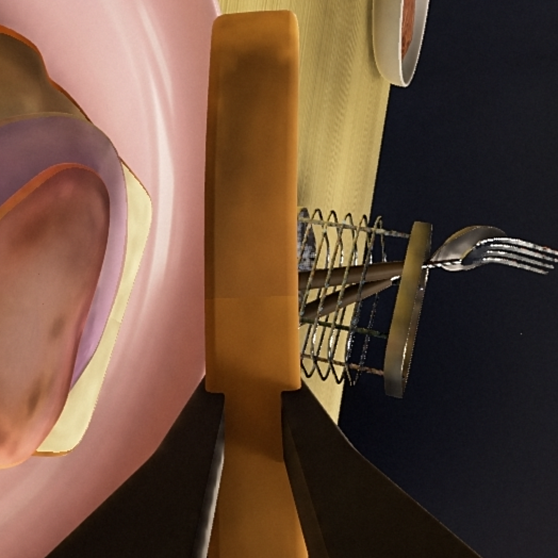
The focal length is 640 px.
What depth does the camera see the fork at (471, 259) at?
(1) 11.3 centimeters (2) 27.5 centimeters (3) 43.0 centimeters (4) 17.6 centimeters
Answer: 3
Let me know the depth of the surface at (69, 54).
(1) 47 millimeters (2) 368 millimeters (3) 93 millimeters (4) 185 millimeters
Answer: 4
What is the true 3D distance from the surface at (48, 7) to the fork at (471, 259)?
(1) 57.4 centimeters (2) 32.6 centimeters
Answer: 2
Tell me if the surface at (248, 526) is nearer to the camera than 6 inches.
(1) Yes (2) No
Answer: 1
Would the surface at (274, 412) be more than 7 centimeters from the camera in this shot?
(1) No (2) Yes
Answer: 2
